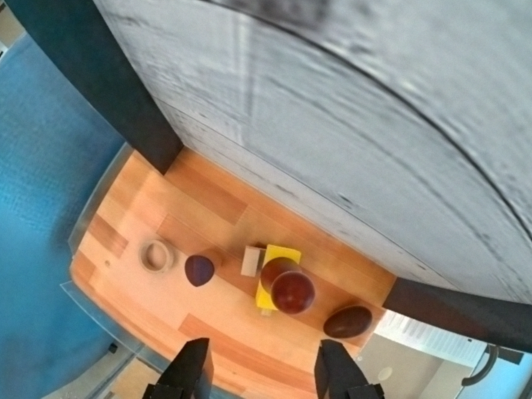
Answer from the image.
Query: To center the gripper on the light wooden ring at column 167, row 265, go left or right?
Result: left
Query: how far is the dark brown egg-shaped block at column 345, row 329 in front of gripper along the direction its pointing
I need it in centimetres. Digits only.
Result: 9.8
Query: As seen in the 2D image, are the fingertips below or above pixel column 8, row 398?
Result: Above
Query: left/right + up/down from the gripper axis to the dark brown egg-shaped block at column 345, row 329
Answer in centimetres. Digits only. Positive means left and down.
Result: (-8.9, 9.2)
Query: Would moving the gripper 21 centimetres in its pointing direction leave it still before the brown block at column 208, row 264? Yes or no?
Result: No
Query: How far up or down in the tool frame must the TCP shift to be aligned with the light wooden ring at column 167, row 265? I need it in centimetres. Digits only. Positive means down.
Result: 2.9
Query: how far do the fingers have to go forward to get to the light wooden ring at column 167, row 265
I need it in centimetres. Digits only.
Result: 13.1
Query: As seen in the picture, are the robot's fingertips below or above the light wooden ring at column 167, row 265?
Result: Below
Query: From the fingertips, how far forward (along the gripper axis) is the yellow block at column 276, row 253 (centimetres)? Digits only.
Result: 10.9
